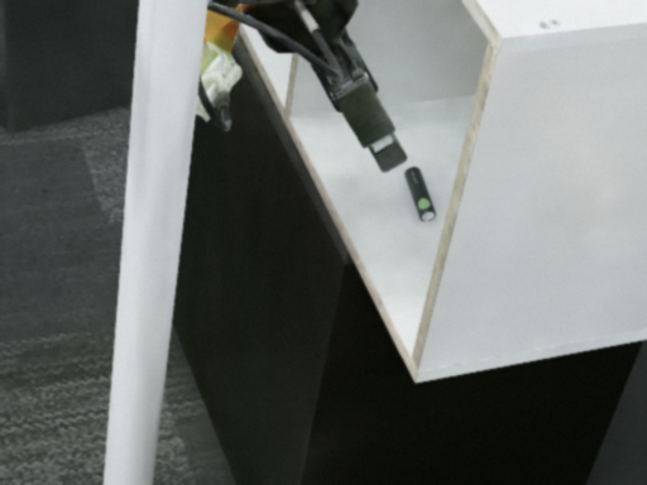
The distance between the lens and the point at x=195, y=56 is 768 millimetres.
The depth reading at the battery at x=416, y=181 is 1265 millimetres.
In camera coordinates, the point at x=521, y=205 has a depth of 1043 millimetres.
